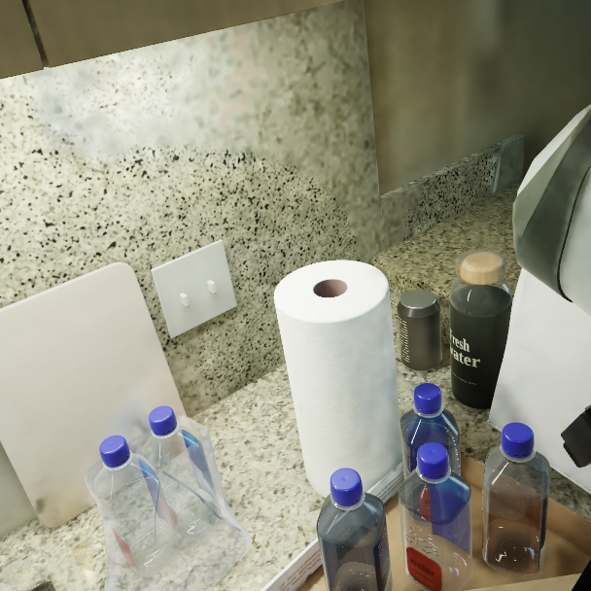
What's the distance between the dark can at (418, 328) and the paper towel roll at (341, 340) (m)? Round it.
about 0.31 metres

How much distance separates the camera from the dark can at (418, 328) (m)? Round it.
about 0.92 metres

Tell me the distance between the camera and the paper towel roll at (341, 340). (Unit: m) Round it.
about 0.64 metres

Could you tell me how far apart the bottle at (509, 520) and pixel (249, 395) really are (m)? Round it.
about 0.48 metres

In this picture, how far from the camera is pixel (249, 395) (m)? Round it.
about 0.98 metres

What is the depth value of pixel (11, 516) (m)? Round it.
about 0.80 metres

What's the extra depth of pixel (397, 125) beyond pixel (468, 360) (m)? Round it.
about 0.20 metres

